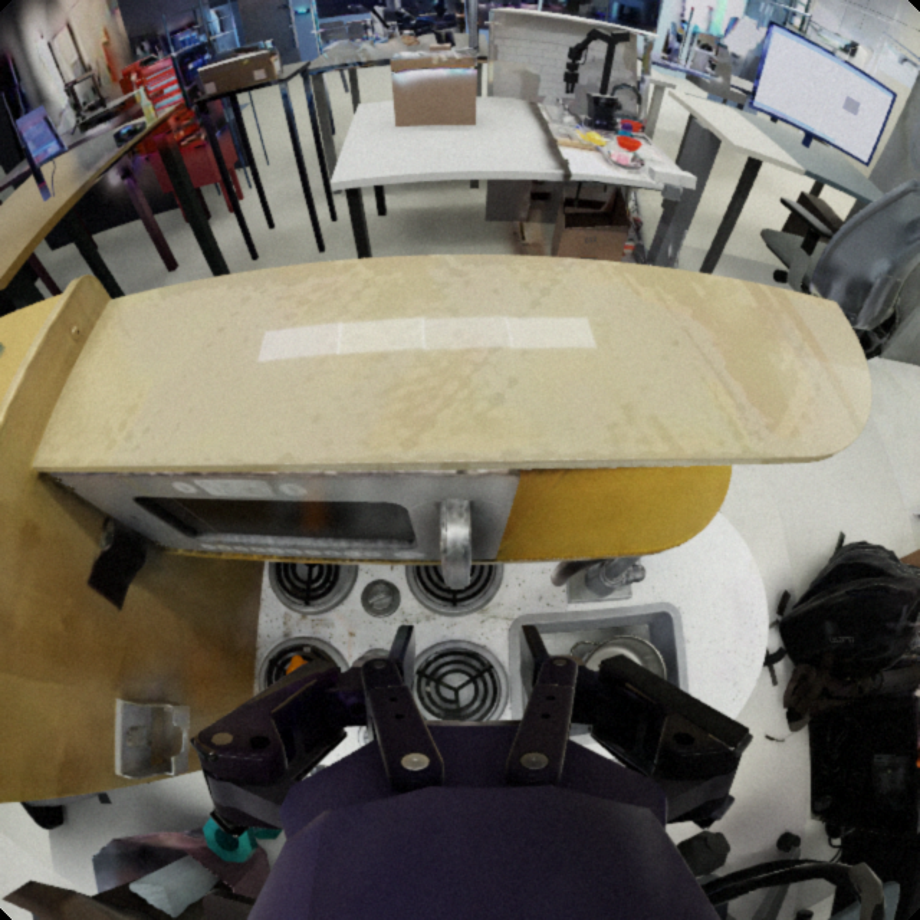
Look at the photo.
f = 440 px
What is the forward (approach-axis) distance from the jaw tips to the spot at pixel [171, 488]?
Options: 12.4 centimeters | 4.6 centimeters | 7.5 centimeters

4.6 centimeters

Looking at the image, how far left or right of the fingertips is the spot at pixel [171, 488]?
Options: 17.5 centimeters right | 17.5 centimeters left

17.5 centimeters left

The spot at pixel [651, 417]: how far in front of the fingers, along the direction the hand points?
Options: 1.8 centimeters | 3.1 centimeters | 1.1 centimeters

3.1 centimeters

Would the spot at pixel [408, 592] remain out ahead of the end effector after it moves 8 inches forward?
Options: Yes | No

Yes

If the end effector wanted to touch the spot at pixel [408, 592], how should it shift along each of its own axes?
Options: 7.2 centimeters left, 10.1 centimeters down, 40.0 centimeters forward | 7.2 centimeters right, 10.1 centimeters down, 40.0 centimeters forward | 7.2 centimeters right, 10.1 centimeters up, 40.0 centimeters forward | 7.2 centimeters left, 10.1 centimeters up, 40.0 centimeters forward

7.2 centimeters left, 10.1 centimeters down, 40.0 centimeters forward

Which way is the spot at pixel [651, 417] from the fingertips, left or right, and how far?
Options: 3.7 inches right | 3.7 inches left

3.7 inches right

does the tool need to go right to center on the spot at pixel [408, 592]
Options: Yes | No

No

